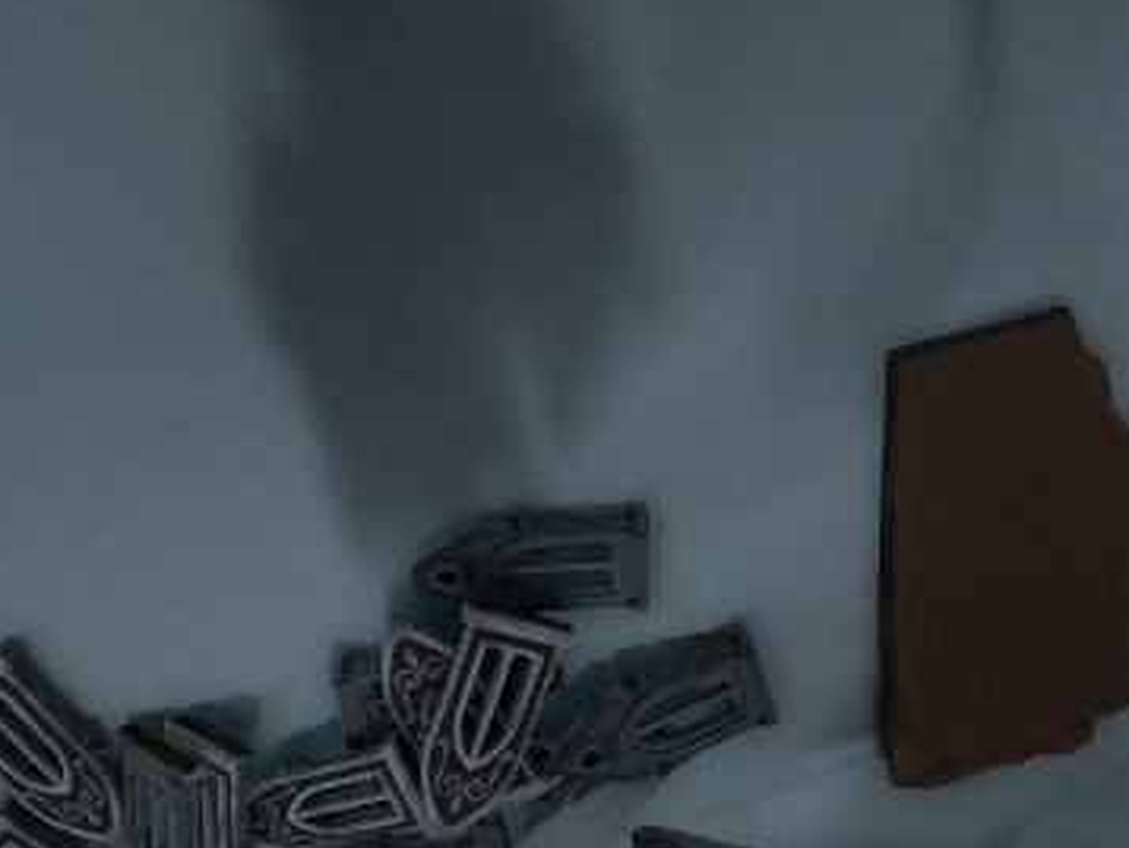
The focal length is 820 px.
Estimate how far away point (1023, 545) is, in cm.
27.6
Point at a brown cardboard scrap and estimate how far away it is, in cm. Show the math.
Position in the image: (975, 517)
Edges: (1037, 310), (1037, 753)
Span in the image = 753 - 310 = 443 px
True span: about 15.6 cm
Distance from the camera = focal length * true span / span in the image = 820 * 15.6 / 443 = 28.9 cm
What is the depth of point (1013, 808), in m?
0.308
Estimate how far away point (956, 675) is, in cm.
28.7
